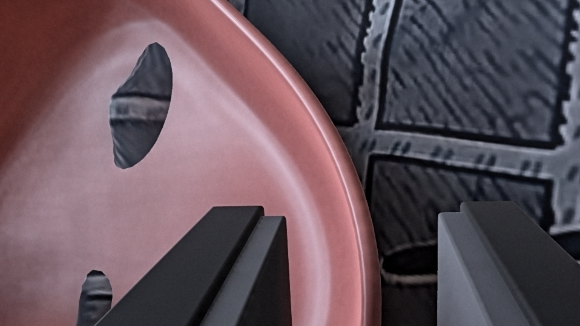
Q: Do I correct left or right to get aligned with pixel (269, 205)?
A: For pixel (269, 205), it's left.
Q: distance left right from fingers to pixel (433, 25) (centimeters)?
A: Probably 1.4 cm to the right.
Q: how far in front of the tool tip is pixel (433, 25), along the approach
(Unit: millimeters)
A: 43 mm from the fingertips.
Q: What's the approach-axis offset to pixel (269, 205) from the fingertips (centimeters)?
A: Close to 4.2 cm.
